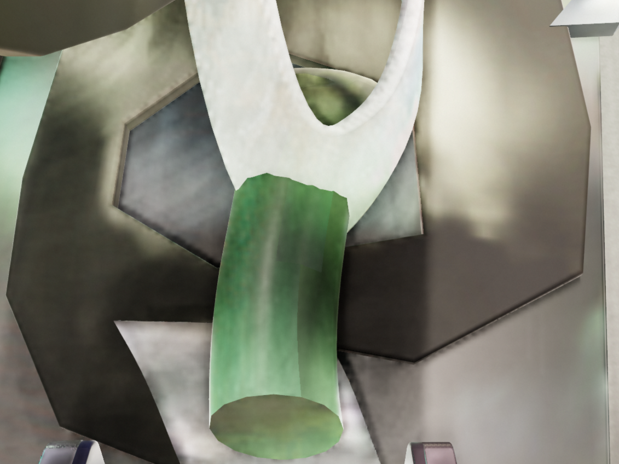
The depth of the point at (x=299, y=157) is 13.1 cm.
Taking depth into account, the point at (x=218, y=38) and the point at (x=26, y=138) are 6.7 cm apart.
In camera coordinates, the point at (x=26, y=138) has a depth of 17.2 cm.
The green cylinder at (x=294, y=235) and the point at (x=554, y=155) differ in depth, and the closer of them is the green cylinder at (x=294, y=235).
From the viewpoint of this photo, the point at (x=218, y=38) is 13.4 cm away.
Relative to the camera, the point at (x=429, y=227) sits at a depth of 15.2 cm.
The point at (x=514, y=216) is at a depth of 15.1 cm.
